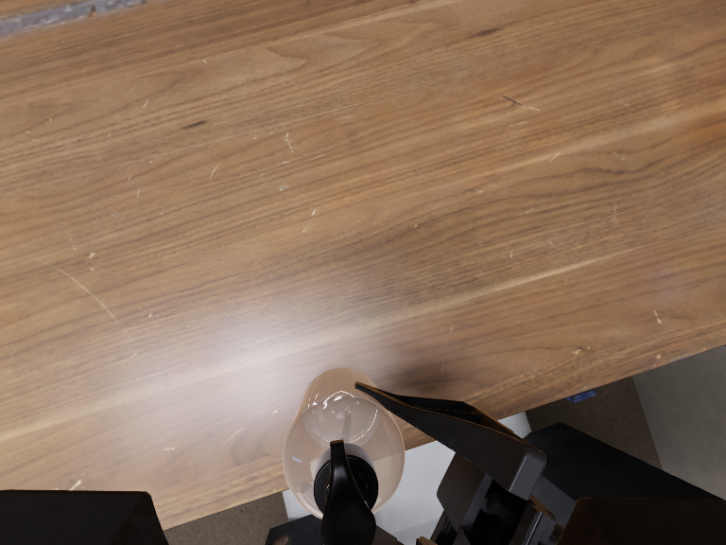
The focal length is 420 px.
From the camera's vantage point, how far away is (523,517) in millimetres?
189

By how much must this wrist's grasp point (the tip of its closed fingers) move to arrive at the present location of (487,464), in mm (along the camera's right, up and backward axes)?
(61, 5, -52)

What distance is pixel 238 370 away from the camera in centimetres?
36.3

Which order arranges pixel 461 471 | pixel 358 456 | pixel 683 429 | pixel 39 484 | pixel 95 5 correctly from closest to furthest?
1. pixel 358 456
2. pixel 461 471
3. pixel 39 484
4. pixel 95 5
5. pixel 683 429

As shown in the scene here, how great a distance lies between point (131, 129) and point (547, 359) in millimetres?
431

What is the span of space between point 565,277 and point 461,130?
6.66 inches

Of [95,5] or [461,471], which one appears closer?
[461,471]

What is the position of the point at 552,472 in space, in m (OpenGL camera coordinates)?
(0.320, -0.338, -0.707)

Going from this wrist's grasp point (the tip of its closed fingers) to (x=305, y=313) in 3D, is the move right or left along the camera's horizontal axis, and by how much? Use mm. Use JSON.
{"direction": "left", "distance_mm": 48}

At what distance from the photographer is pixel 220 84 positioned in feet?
1.272

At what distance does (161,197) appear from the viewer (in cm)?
37.4

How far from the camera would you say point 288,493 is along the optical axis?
0.848 metres

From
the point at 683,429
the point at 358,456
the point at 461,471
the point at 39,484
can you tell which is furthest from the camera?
the point at 683,429

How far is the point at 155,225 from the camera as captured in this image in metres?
0.371

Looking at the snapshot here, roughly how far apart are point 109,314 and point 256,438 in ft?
0.544

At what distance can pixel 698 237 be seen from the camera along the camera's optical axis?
1.316 ft

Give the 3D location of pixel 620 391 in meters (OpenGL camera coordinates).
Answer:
(0.784, -0.361, -1.274)

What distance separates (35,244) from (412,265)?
1.084ft

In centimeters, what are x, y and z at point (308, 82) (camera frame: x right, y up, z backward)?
(-5.1, 17.8, -39.3)

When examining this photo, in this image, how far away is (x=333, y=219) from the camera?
1.251 feet

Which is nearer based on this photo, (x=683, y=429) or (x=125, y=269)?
(x=125, y=269)

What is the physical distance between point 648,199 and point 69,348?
54.4 centimetres

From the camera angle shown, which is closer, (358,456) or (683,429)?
(358,456)

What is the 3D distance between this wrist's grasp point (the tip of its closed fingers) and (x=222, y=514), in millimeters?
1240

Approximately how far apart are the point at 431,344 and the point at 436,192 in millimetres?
140

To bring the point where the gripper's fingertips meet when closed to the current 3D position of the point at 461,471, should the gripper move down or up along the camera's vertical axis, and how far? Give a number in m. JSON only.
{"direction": "down", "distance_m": 0.026}

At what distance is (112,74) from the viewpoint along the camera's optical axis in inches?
15.06
